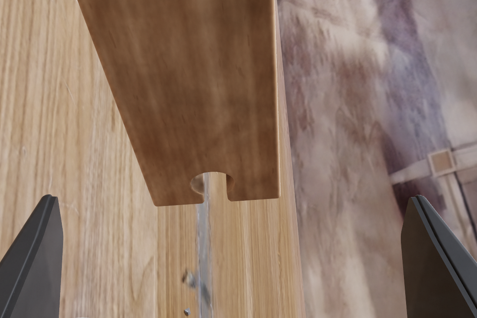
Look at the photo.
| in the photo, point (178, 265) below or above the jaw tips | Below. |
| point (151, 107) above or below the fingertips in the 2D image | Above. |
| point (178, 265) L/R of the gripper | Left. |
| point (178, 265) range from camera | 45.6 centimetres. |
